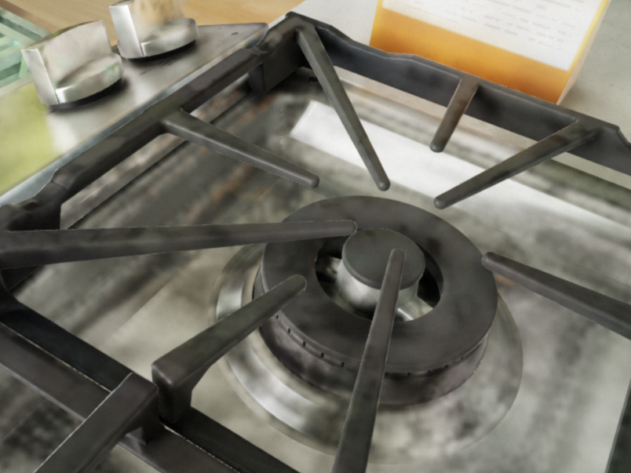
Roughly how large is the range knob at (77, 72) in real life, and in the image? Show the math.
Physical size: about 4.5 cm
Edges: (61, 29), (89, 102)
Size in pixels = sqrt((89 - 61)^2 + (102 - 29)^2) = 78 px
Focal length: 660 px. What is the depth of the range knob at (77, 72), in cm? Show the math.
Depth = focal length * physical size / size in pixels = 660 * 4.5 / 78 = 38.1 cm
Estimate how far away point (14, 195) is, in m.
0.30
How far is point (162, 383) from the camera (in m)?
0.23
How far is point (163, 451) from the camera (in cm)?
23.5
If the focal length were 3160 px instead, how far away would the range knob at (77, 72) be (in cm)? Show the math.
Depth = focal length * physical size / size in pixels = 3160 * 4.5 / 78 = 182.3 cm
